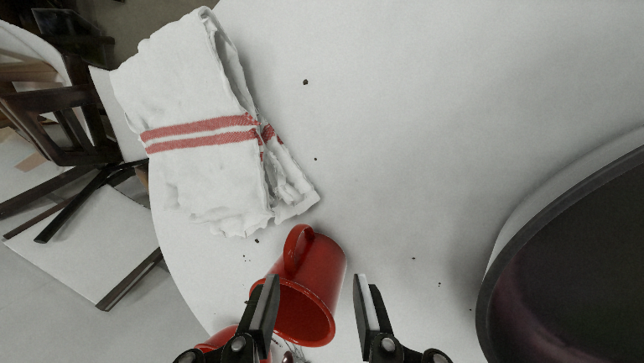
**Question:** Please say whether pixel [190, 127] lies to the right of the robot's hand. Reply YES or NO.
**Answer:** NO

**Question:** Please say whether pixel [619, 73] lies to the right of the robot's hand. Reply YES or NO.
**Answer:** YES

**Question:** Please say whether the white cloth at [209, 125] lies to the right of the robot's hand. Reply YES or NO.
**Answer:** NO

**Question:** Please say whether pixel [205, 172] lies to the right of the robot's hand. Reply YES or NO.
**Answer:** NO

**Question:** how far forward along the gripper's axis is the white cloth at [209, 125] relative to the finger tips
Reply in plain English.
**Answer:** It's 9.4 centimeters.

**Question:** Which way, up or down in the wrist camera picture, should the jaws move so they point straight at the white cloth at [209, 125]? Reply in plain English.
**Answer:** Shift up.

